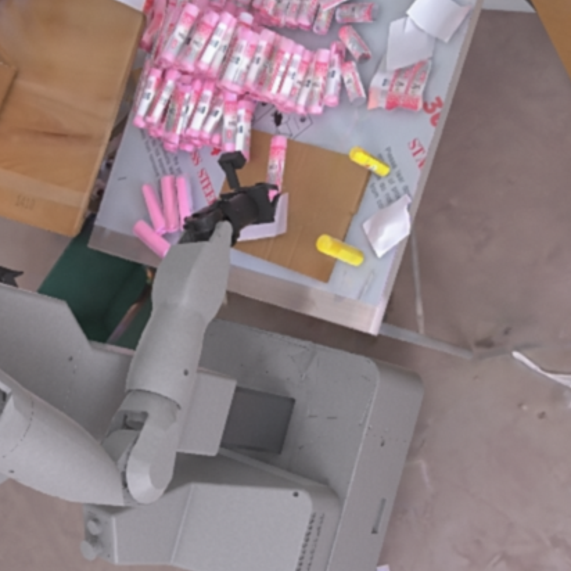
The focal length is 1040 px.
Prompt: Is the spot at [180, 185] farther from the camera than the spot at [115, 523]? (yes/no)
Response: yes

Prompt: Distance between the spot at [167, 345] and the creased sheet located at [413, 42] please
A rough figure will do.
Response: approximately 0.7 meters

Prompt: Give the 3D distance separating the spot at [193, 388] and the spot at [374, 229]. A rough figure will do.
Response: approximately 0.4 meters

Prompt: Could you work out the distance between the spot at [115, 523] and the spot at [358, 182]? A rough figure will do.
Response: approximately 0.8 meters

